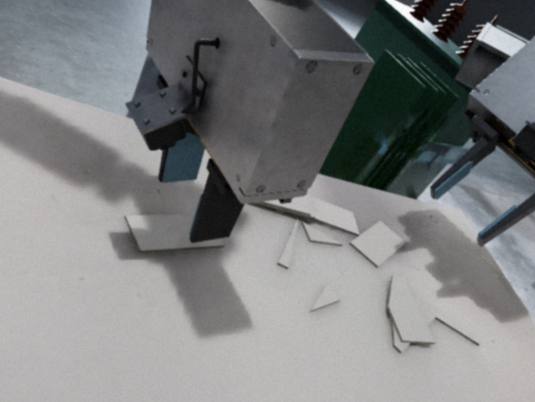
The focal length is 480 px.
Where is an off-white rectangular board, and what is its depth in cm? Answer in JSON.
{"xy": [382, 244], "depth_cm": 48.7}
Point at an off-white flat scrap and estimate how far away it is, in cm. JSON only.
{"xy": [407, 333], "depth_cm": 40.3}
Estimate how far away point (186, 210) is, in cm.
40.0
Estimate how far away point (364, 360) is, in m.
0.369
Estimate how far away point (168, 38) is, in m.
0.289
